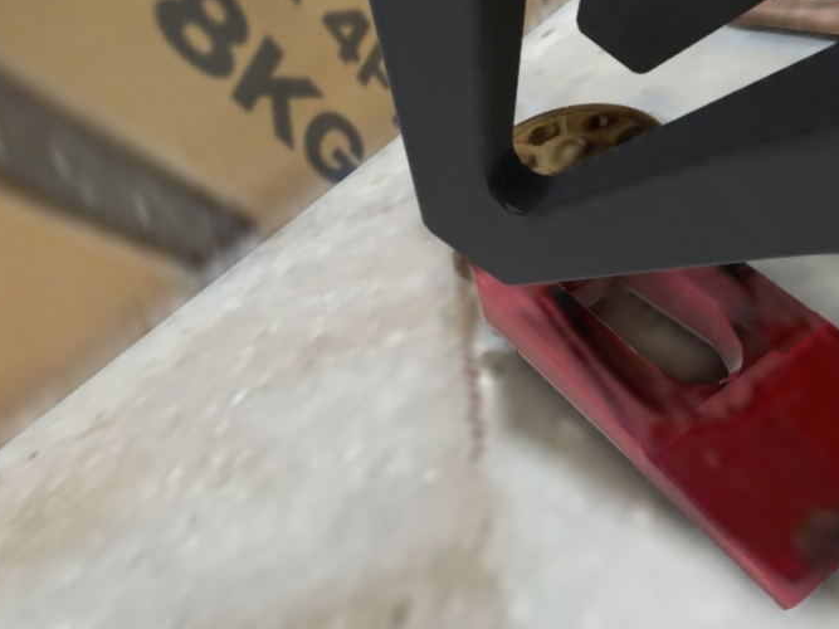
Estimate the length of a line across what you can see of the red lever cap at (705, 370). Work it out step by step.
True size ≈ 3.7 cm
Opposite edges: (625, 454), (784, 289)
Size in pixels = √((784 − 625)² + (454 − 289)²) = 229 px
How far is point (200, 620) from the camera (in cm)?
7.6
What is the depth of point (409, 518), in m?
0.077
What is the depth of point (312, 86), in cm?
12.7
